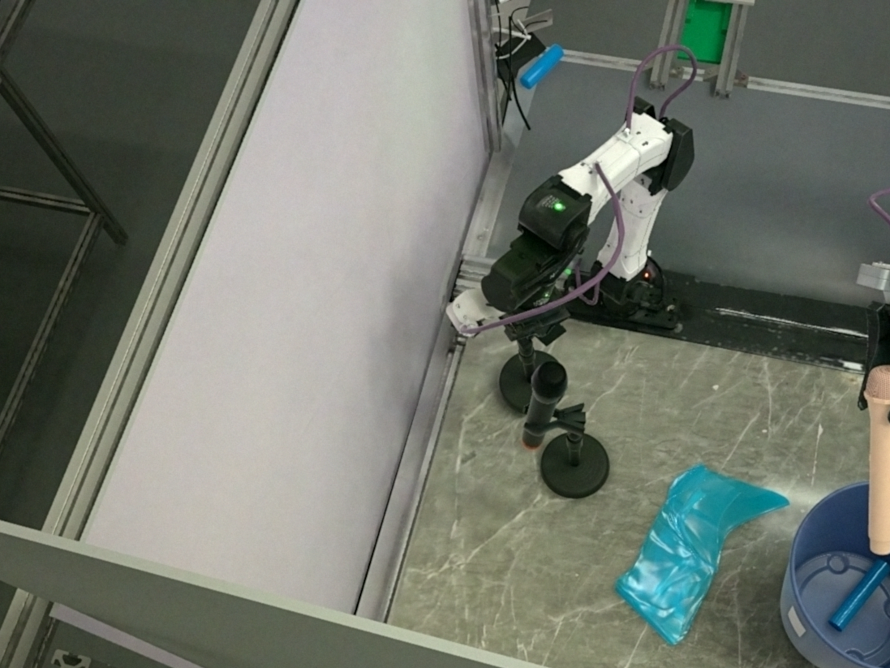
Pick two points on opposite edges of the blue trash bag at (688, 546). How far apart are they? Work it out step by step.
Real size ≈ 27.2 cm
Edge pixels: (636, 612), (740, 481)
Size in pixels = √((740 − 636)² + (612 − 481)²) = 167 px
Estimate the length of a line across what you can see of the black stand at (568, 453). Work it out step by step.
Real size ≈ 10.5 cm
Edge pixels: (539, 467), (597, 440)
Size in pixels = √((597 − 539)² + (467 − 440)²) = 64 px
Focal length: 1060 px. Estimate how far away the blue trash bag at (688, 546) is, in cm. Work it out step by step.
Depth = focal length × real size ÷ size in pixels = 1060 × 27.2 ÷ 167 = 172.6 cm
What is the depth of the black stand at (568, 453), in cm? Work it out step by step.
Depth = focal length × real size ÷ size in pixels = 1060 × 10.5 ÷ 64 = 173.9 cm
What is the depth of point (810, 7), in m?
3.000
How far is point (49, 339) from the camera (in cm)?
263.0
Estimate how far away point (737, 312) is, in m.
1.812
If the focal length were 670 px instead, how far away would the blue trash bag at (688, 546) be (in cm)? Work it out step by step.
Depth = focal length × real size ÷ size in pixels = 670 × 27.2 ÷ 167 = 109.1 cm
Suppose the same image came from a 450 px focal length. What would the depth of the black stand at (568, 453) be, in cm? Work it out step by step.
Depth = focal length × real size ÷ size in pixels = 450 × 10.5 ÷ 64 = 73.8 cm
